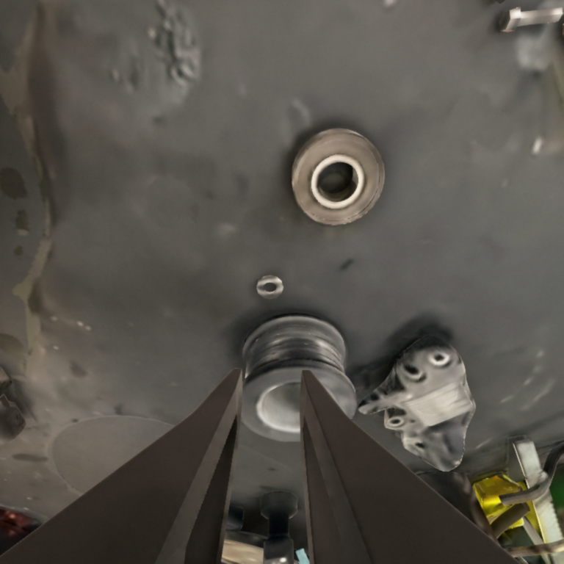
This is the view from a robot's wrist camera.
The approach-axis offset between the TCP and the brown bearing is 1.6 in.
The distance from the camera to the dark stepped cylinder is 9.6 in.
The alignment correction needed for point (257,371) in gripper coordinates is 0.3 in left and 0.7 in down.
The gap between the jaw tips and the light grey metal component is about 4.2 in.
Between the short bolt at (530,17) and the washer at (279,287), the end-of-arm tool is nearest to the washer.
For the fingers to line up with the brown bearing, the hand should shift 0.9 in right.
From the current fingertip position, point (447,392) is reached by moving 3.6 in right, 1.8 in down and 1.7 in forward.
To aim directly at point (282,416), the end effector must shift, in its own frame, down.
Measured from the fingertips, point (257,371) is 1.3 in away.
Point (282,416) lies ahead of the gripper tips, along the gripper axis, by 1.4 in.
